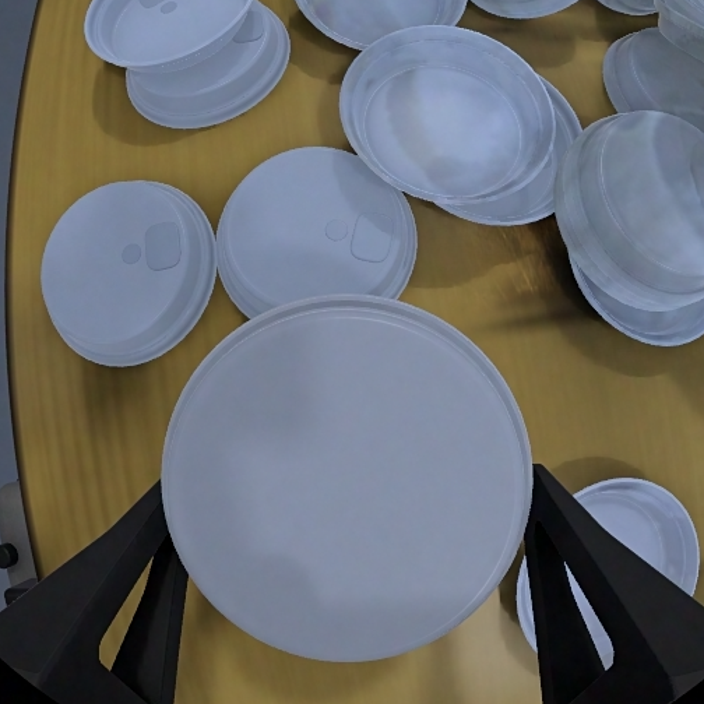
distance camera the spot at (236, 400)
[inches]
The depth is 4.0 inches.
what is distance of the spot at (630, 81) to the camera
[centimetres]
I'd say 21.2 centimetres.
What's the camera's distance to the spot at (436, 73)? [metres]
The spot at (436, 73) sits about 0.207 metres away.
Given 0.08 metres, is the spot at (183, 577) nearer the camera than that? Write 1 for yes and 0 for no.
0
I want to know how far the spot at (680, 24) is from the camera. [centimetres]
17.9 centimetres from the camera.
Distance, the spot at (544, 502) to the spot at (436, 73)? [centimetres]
About 17.9 centimetres apart.
